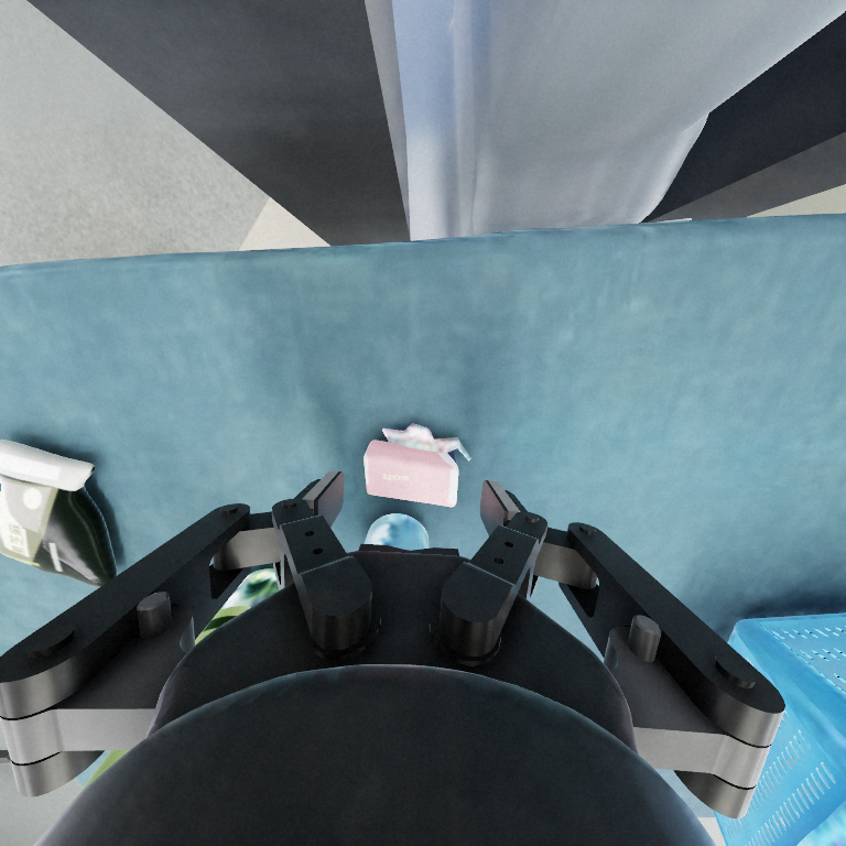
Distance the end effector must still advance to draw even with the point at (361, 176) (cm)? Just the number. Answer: 14.7
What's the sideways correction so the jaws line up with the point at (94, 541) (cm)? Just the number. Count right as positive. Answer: -22.3
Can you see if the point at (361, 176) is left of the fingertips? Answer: yes
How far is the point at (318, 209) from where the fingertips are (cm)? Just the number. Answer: 36.0
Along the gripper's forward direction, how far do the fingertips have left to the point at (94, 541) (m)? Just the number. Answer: 0.030
